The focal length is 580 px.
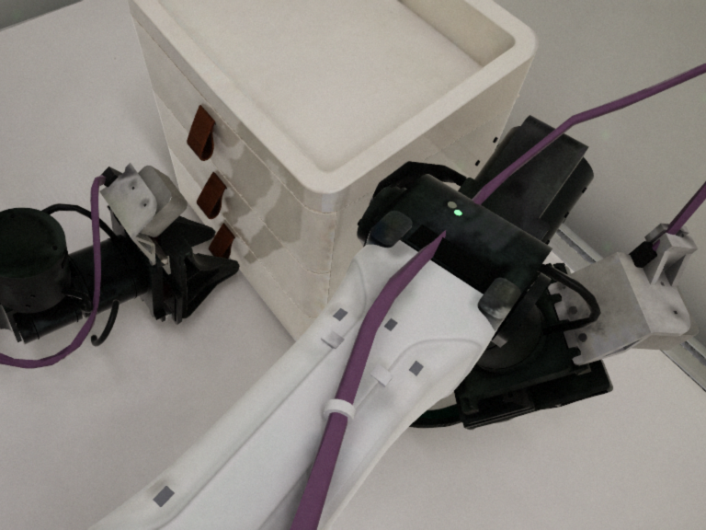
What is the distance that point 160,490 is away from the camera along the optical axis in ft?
0.528

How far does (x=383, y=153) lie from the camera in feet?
1.207

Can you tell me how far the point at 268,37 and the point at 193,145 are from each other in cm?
10.2

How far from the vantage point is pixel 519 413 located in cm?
40.5

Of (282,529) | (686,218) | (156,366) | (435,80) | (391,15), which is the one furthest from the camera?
(156,366)

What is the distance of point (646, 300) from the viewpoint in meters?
0.359

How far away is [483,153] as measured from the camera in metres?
0.469

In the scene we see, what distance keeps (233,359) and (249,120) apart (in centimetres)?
26.7

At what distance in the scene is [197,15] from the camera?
45.2 centimetres

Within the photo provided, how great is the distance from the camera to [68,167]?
67.1 centimetres

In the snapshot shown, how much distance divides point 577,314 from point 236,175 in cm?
26.8

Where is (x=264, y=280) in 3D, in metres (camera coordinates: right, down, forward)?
(-0.086, 0.015, 0.556)

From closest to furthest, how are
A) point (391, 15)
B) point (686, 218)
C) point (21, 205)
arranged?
point (686, 218) < point (391, 15) < point (21, 205)

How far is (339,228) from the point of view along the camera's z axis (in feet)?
1.301

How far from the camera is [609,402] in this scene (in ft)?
1.892

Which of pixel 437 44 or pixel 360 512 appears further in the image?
pixel 360 512

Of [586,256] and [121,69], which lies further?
[121,69]

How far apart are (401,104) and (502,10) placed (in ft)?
0.317

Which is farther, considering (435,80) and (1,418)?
(1,418)

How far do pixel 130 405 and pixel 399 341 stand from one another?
1.345 ft

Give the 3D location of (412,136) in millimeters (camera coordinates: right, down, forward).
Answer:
(37, -82, 373)

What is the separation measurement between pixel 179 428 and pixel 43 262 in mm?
214

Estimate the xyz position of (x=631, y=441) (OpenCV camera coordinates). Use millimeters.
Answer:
(260, 165, 559)
